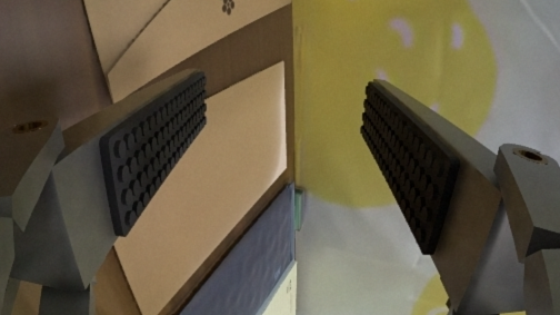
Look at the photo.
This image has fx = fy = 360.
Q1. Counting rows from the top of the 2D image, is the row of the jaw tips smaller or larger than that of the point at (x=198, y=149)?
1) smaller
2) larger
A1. 1

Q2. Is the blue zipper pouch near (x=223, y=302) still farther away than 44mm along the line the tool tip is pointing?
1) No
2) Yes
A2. 2

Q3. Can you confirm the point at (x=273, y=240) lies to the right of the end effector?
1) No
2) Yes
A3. 1

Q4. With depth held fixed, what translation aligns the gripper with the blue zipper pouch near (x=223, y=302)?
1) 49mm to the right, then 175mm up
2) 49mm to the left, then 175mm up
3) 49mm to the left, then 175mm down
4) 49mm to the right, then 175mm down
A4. 3

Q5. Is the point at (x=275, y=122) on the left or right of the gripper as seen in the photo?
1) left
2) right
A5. 1

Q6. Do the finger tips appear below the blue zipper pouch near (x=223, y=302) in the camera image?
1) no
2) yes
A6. 1

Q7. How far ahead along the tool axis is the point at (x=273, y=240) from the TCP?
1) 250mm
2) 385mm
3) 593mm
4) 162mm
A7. 4

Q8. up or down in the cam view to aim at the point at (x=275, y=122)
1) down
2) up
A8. 1

